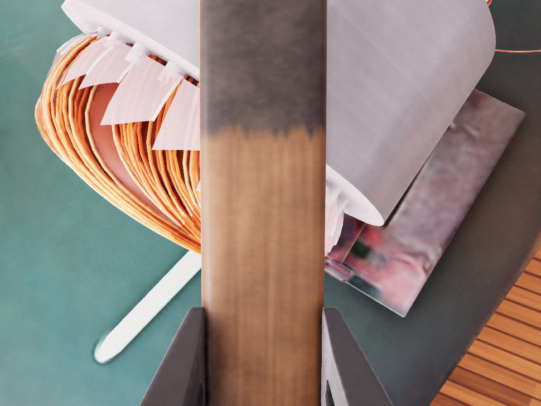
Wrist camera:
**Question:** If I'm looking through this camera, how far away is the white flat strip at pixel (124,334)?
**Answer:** 36.6 cm

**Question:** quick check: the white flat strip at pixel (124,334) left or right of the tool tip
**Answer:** left

